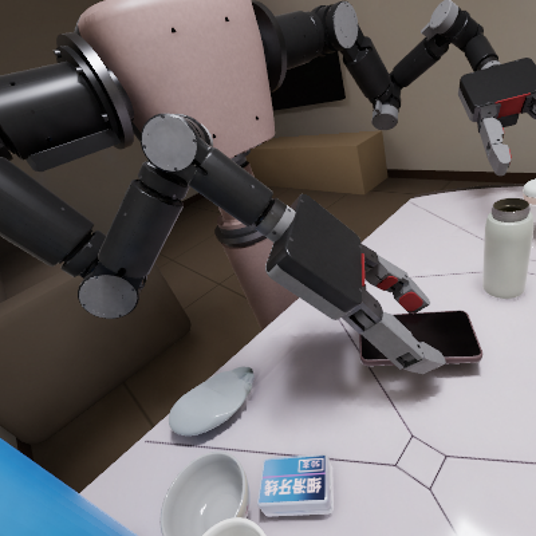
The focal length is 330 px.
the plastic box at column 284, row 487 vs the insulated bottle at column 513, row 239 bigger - The insulated bottle
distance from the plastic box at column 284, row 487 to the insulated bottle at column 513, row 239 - 0.464 metres
